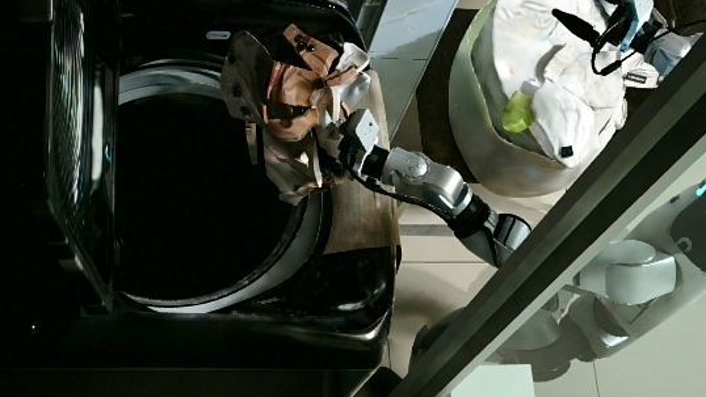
point (386, 329) distance to camera: 165 centimetres
the crumpled cloth at (255, 93) camera distance: 159 centimetres
camera depth of point (230, 97): 161 centimetres
point (403, 283) depth value: 265 centimetres
the lime green cloth at (516, 110) minus point (251, 79) depth: 43 centimetres
point (356, 56) camera depth: 162 centimetres
estimated depth of point (609, 105): 208 centimetres
